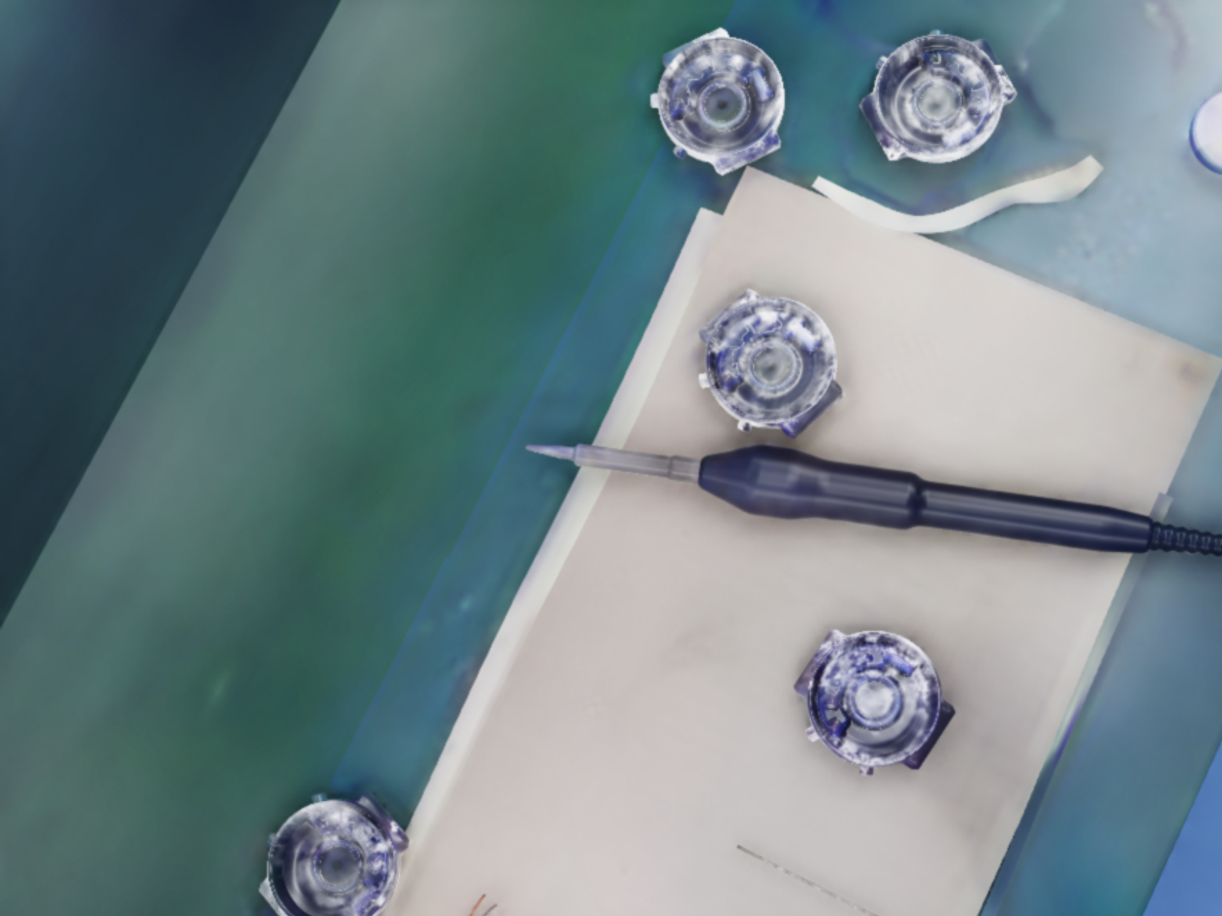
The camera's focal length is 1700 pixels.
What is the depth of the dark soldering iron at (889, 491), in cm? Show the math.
Actual span: about 2.0 cm
Edges: (884, 528), (893, 469)
Apparent span = sqrt((893 - 884)^2 + (528 - 469)^2) = 60 px
Distance from the camera = focal length * actual span / apparent span = 1700 * 2.0 / 60 = 56.7 cm
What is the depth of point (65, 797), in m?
0.591
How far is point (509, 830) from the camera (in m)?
0.575
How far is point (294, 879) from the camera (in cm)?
57.7
